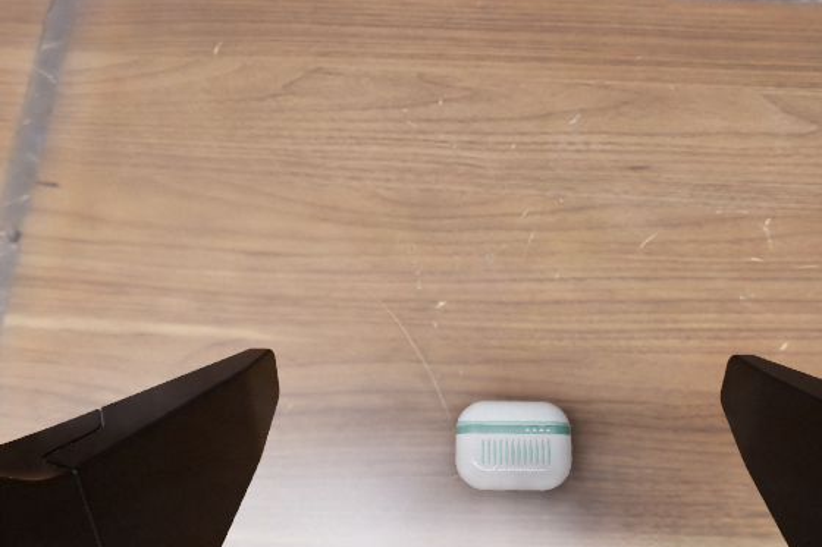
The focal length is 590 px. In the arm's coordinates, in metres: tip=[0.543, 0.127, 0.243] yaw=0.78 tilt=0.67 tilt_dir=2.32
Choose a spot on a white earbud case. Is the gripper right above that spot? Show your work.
White earbud case: pixel (530, 459)
Where the gripper would land: (469, 442)
Error right in the picture ≈ 0.031 m
Error up in the picture ≈ -0.008 m
Picture right, in the arm's axes = (cos(yaw), sin(yaw)) = (cos(0.78), sin(0.78)) = (0.711, 0.703)
Picture up, in the arm's axes = (-sin(yaw), cos(yaw)) = (-0.703, 0.711)
Move = error right * picture right + error up * picture up = 0.031 * (0.711, 0.703) + (-0.008) * (-0.703, 0.711) = (0.028, 0.016) m
Goal = tip + move = (0.543, 0.127) + (0.028, 0.016) = (0.571, 0.143) m
Distance to move = sqrt(0.028^2 + 0.016^2) = 0.032 m
Lined up (within 0.02 m)? 0.032 >= 0.02, so no
